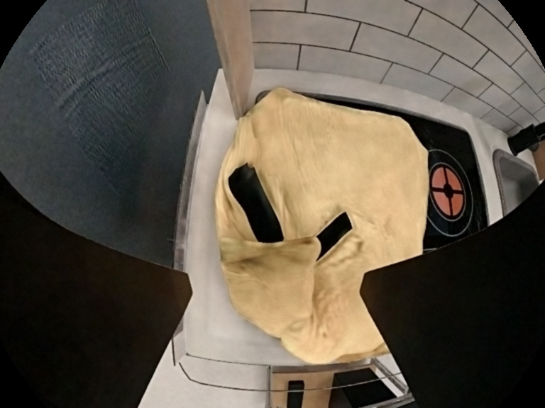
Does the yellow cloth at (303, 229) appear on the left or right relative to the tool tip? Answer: right
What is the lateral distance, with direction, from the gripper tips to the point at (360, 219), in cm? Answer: right 6.1 centimetres
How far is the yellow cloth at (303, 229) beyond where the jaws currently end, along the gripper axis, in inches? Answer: about 2.5 inches
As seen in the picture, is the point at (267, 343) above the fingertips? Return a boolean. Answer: false
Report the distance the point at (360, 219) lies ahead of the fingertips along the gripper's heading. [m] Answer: about 0.065 metres
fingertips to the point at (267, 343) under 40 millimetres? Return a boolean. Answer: false
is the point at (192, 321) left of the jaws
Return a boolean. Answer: true
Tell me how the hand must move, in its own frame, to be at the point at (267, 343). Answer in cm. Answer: left 0.6 centimetres, down 8.7 centimetres, forward 2.9 centimetres
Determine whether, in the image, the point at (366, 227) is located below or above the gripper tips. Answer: above
